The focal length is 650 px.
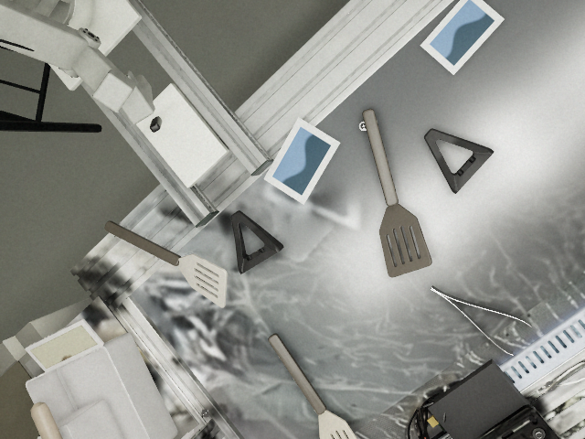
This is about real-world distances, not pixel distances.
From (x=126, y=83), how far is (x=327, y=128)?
268 mm

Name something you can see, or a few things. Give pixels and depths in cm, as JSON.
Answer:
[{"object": "beige cylinder", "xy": [38, 412], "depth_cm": 87.5}, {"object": "picture card", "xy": [295, 173], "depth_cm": 86.4}, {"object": "turner", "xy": [189, 274], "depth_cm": 91.4}]

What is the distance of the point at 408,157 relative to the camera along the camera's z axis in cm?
82.5

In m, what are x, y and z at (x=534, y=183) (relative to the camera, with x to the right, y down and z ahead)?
(0.291, -0.043, 0.788)

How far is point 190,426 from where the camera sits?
955mm

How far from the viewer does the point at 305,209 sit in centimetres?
87.0

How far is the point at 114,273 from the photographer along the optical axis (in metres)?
0.964

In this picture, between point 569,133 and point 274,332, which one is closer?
point 569,133

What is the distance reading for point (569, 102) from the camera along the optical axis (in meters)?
0.767

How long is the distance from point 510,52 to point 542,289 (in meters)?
0.289

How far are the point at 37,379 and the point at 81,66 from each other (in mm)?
485

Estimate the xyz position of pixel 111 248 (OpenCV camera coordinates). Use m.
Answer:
(-0.269, 0.043, 0.970)

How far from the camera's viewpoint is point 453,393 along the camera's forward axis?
0.826 meters

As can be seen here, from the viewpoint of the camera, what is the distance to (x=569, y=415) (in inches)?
31.88

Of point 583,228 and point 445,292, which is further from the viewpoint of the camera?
point 445,292

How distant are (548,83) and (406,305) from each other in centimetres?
32.1

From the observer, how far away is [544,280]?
79.8 cm

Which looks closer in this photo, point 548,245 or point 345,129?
point 548,245
